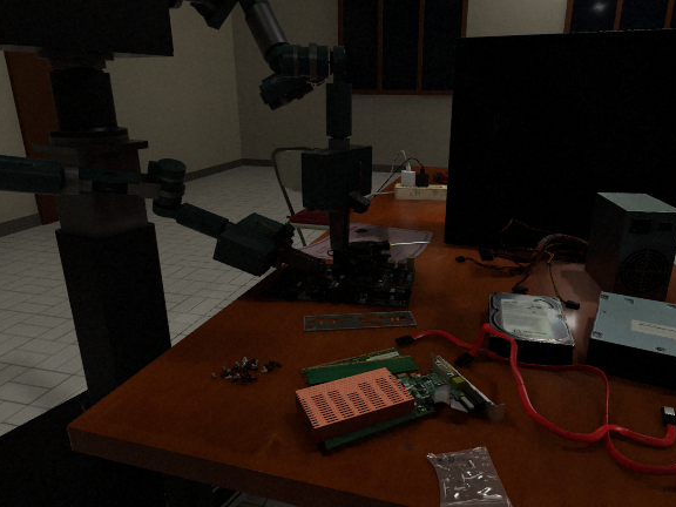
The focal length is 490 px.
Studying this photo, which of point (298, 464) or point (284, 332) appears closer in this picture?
point (298, 464)

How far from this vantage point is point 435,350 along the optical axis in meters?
0.63

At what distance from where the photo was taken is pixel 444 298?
2.582 feet

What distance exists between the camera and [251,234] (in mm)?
834

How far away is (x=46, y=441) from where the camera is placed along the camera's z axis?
4.029 ft

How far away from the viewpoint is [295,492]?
434mm

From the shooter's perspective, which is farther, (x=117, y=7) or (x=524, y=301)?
(x=117, y=7)

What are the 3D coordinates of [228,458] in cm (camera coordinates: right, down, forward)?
(-10.1, 18.9, 45.8)

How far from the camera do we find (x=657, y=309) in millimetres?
639

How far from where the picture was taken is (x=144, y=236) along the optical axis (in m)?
1.04

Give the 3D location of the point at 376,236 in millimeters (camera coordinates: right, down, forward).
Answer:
(89, -39, 1118)

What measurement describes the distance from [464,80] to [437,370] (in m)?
0.62

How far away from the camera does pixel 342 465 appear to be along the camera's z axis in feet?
1.46

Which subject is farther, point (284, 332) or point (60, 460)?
point (60, 460)

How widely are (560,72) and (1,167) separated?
92.1 centimetres

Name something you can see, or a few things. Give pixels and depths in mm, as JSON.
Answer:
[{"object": "black cpu cooler", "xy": [346, 261], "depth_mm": 814}, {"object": "red sata cables", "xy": [671, 421], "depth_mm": 471}, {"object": "silver power supply", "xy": [634, 237], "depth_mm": 730}, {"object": "silver optical drive", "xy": [635, 355], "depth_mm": 542}, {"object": "graphics card", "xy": [346, 411], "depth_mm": 477}]

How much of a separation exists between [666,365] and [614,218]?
0.31 m

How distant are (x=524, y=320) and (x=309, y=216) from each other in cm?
206.6
